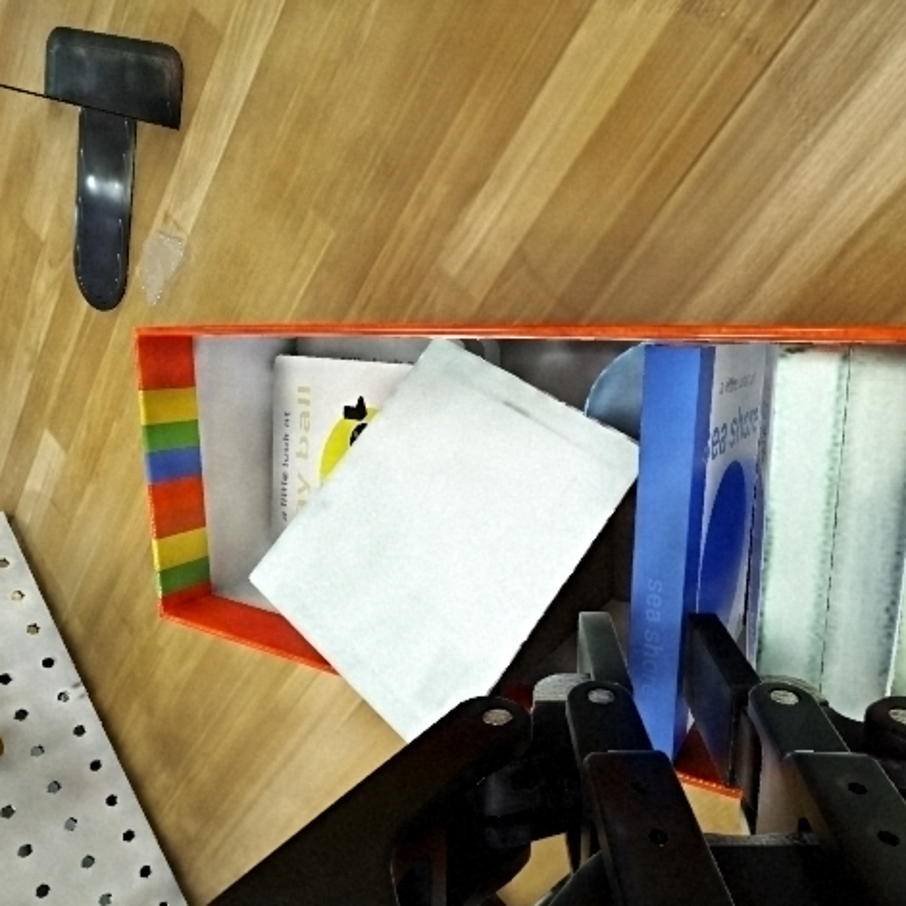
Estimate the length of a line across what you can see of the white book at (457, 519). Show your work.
Actual size ≈ 10.1 cm
Opposite edges: (339, 673), (554, 396)
Apparent size = √((554 - 339)² + (673 - 396)²) = 351 px
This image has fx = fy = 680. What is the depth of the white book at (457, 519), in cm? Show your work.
Depth = focal length × actual size / apparent size = 680 × 10.1 / 351 = 19.6 cm
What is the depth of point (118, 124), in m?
0.362
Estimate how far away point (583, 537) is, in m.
0.184
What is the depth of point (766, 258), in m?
0.224
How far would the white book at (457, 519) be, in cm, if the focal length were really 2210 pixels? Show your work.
Depth = focal length × actual size / apparent size = 2210 × 10.1 / 351 = 63.6 cm
